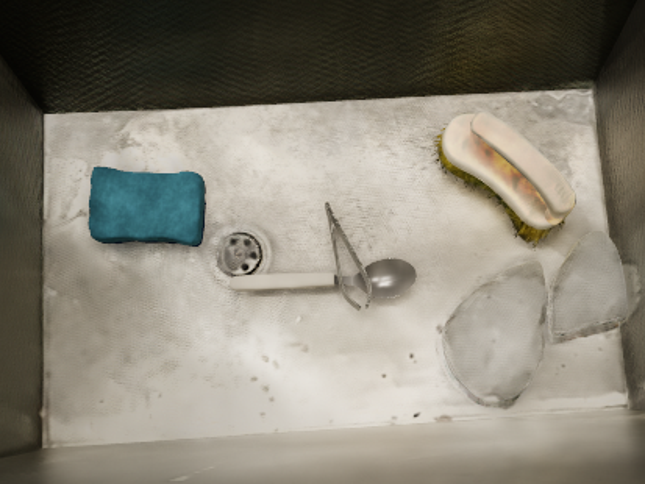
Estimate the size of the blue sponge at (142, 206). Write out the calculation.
True span: about 11.0 cm
Edges: (89, 203), (205, 210)
Span in pixels = sqrt((205 - 89)^2 + (210 - 203)^2) = 116 px
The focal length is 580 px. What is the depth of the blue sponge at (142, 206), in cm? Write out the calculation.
Distance = focal length * true span / span in pixels = 580 * 11.0 / 116 = 55.0 cm
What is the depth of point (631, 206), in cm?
54.6
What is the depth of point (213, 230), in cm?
58.8
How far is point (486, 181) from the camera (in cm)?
55.6
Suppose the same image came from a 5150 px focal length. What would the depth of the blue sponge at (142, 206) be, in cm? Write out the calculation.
Distance = focal length * true span / span in pixels = 5150 * 11.0 / 116 = 488.4 cm
